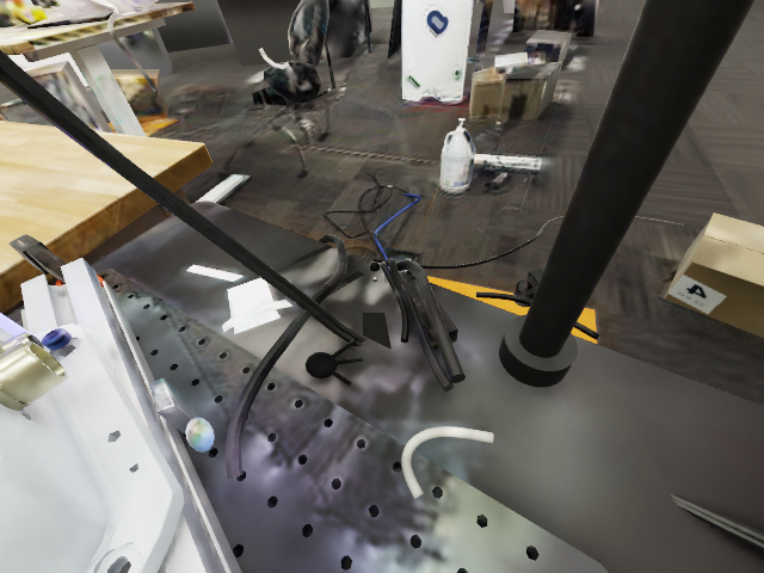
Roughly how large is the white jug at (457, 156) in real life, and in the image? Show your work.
True size ≈ 33.7 cm
Opposite edges: (453, 189), (463, 118)
Size in pixels = sqrt((463 - 453)^2 + (189 - 118)^2) = 72 px
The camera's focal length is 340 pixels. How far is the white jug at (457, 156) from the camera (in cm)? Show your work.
Distance from the camera = focal length * true size / size in pixels = 340 * 33.7 / 72 = 159.1 cm
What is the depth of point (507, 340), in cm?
24.1
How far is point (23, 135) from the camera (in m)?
0.689
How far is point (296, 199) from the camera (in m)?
1.845
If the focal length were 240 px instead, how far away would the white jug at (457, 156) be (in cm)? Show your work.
Distance from the camera = focal length * true size / size in pixels = 240 * 33.7 / 72 = 112.3 cm
